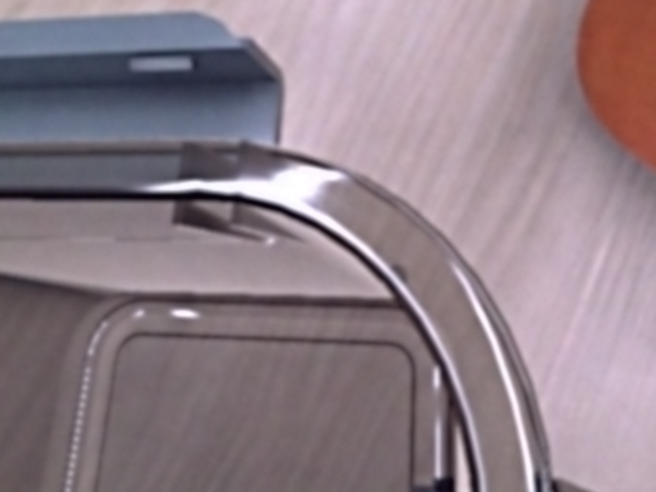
From where the picture was taken, the surface at <363, 120> is about 20.5 centimeters away.
The distance from the camera to the surface at <560, 70> is 18.7 centimeters.
The depth of the surface at <362, 0> is 20.9 centimeters.
The surface at <540, 37> and the surface at <560, 70> are 1.6 centimeters apart.
The surface at <542, 19> is at a depth of 19.0 centimeters.
